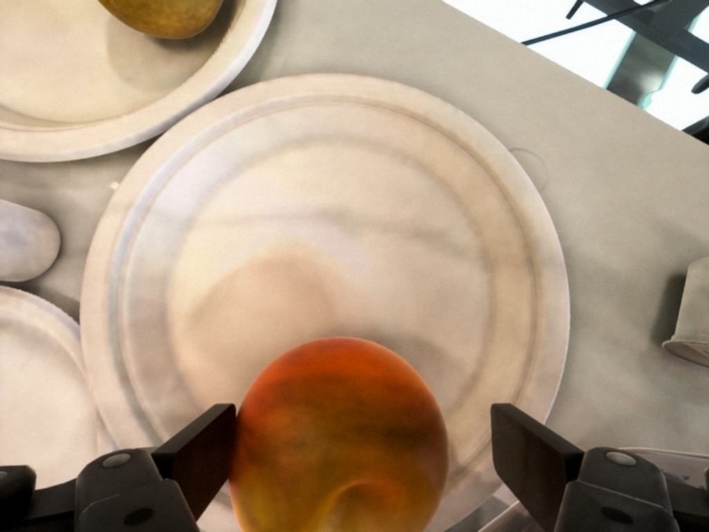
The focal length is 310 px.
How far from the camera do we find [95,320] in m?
0.136

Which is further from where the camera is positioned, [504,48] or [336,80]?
[504,48]

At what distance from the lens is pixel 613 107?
0.179 metres

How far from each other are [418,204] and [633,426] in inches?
6.15

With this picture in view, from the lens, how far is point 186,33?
16.1 centimetres

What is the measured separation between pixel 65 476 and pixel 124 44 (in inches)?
8.93

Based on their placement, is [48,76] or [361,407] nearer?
[361,407]

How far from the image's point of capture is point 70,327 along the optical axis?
0.470 feet

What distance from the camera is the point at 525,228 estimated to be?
0.481 ft

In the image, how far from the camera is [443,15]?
185mm

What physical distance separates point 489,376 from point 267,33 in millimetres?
223

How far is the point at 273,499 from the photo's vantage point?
8.1cm

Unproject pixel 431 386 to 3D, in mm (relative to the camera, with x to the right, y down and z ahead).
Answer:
(38, 59, 152)

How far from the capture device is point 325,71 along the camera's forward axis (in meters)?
0.178

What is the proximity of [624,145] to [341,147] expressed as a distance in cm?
16.1

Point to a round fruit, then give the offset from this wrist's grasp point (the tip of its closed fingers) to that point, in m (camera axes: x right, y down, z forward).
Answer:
[340, 433], offset (-0.006, -0.014, -0.036)

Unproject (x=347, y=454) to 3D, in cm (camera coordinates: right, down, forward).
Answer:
(-0.2, 4.9, 8.0)

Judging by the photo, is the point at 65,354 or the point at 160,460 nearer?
the point at 160,460
